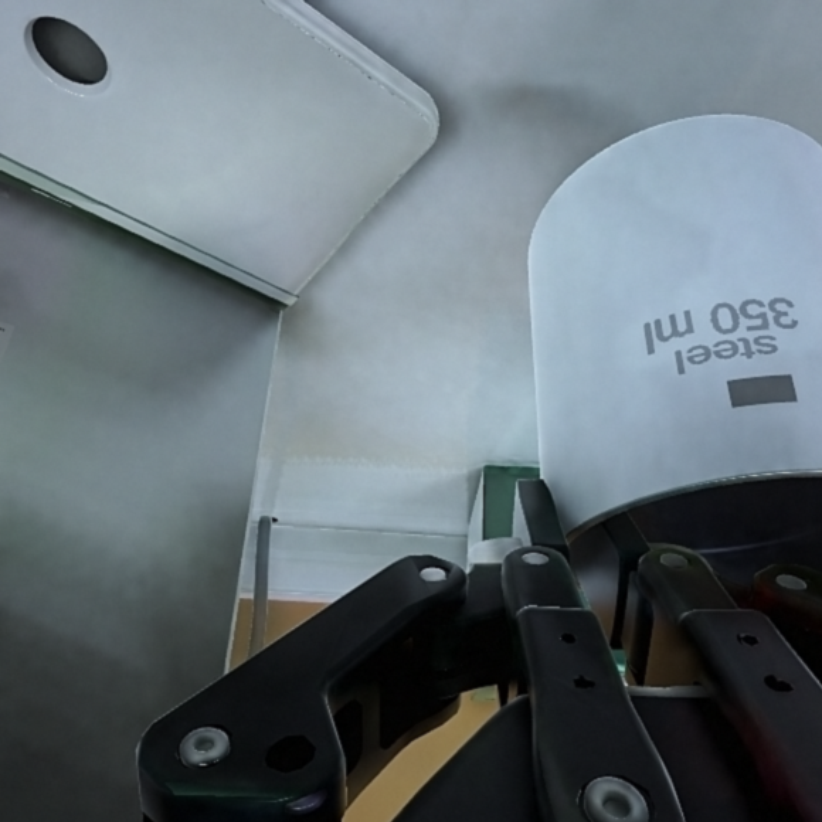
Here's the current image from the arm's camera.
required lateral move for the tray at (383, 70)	left
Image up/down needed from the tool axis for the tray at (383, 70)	up
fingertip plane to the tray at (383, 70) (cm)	5.6
